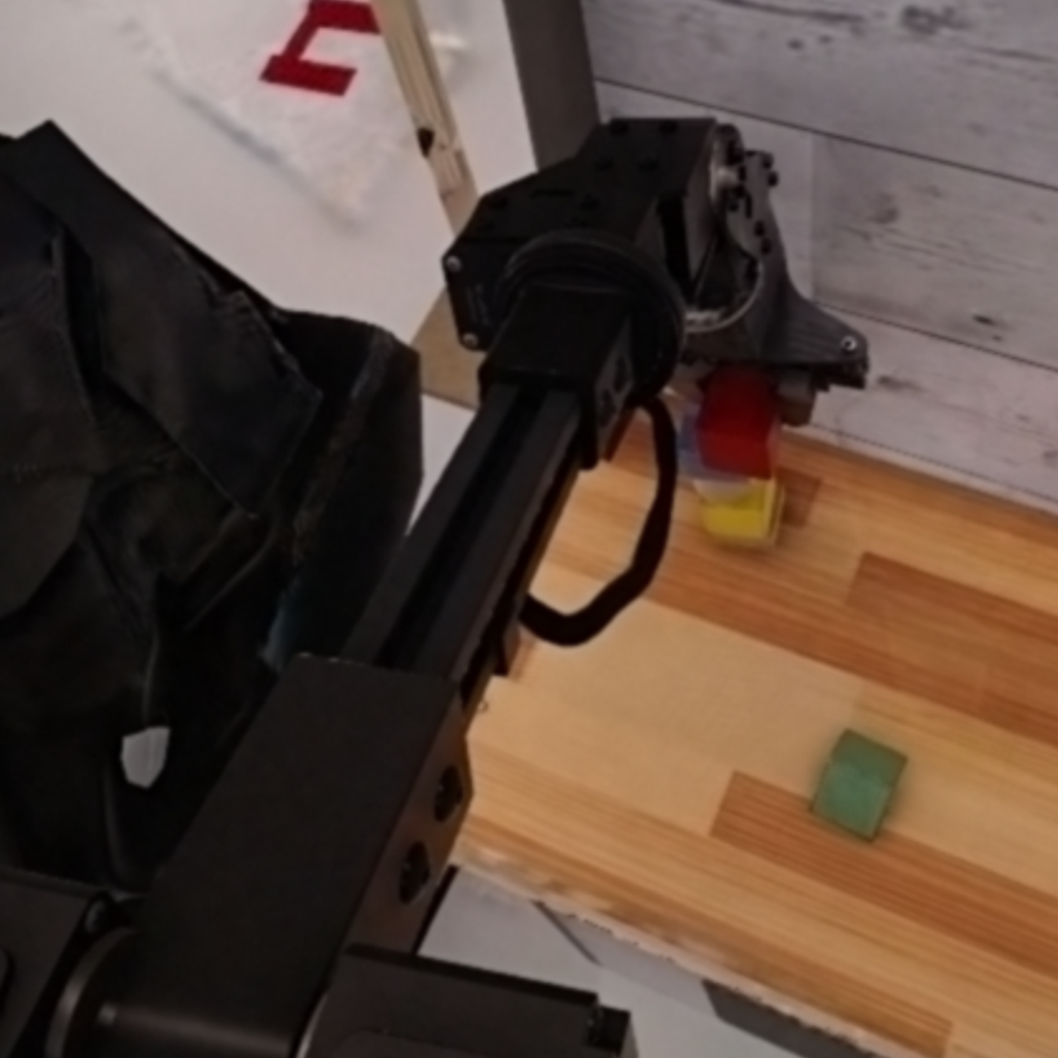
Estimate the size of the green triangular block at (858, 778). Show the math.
Actual size ~ 4.0 cm
Endpoints: (839, 826), (875, 741)
Apparent size = sqrt((875 - 839)**2 + (826 - 741)**2) = 92 px
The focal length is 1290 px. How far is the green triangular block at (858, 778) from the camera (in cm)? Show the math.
Depth = focal length * actual size / apparent size = 1290 * 4.0 / 92 = 56.1 cm
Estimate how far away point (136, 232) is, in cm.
75.9
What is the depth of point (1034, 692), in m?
0.573
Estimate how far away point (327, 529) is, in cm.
83.9
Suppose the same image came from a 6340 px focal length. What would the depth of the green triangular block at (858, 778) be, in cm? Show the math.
Depth = focal length * actual size / apparent size = 6340 * 4.0 / 92 = 275.7 cm
